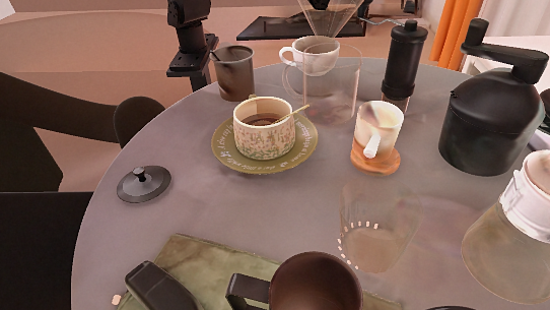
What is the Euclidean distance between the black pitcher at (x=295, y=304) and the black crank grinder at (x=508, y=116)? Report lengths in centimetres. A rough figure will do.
That's roughly 34 centimetres.

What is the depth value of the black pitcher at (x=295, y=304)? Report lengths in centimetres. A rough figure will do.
Somewhere near 32 centimetres.

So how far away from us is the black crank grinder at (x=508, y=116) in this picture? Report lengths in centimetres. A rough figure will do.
The camera is 39 centimetres from the black crank grinder at (x=508, y=116).

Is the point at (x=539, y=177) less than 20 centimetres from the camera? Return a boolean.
false

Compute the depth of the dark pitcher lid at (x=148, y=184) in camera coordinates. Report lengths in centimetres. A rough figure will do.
46 centimetres or so.

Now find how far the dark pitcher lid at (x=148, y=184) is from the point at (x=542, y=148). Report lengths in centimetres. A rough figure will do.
Around 58 centimetres, point to point.

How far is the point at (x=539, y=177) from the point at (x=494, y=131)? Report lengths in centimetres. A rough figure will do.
Estimated: 11 centimetres.

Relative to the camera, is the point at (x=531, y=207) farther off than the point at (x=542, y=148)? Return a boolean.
false

